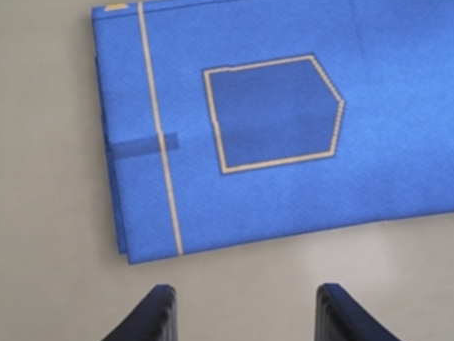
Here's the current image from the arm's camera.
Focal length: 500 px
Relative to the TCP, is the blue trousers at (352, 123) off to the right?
Yes.
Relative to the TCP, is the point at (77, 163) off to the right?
No.
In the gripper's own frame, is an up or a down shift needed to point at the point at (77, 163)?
Down.
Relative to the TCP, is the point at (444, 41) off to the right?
Yes.
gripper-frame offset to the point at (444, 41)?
Right 126 mm, then up 55 mm, then forward 209 mm.
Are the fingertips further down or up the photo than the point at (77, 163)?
Down.
